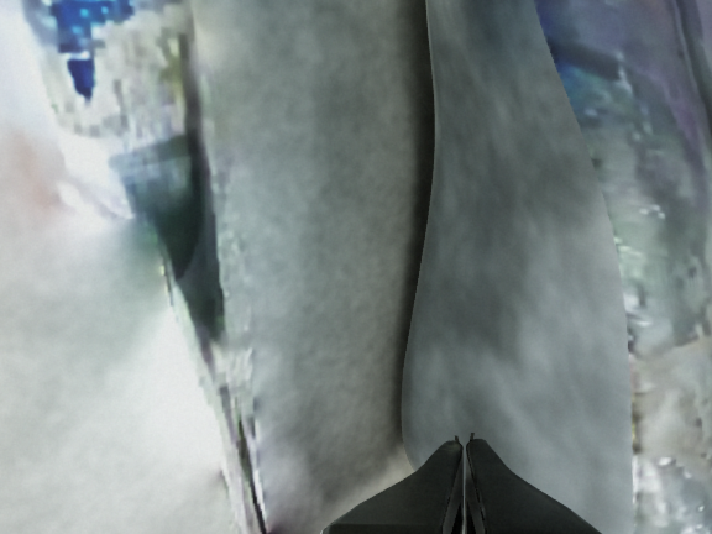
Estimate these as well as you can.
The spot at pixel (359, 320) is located 12.8 cm from the end effector's fingertips.
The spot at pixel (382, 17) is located 16.6 cm from the end effector's fingertips.
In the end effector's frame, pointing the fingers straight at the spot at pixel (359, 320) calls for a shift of 4.2 cm left and 1.2 cm down.
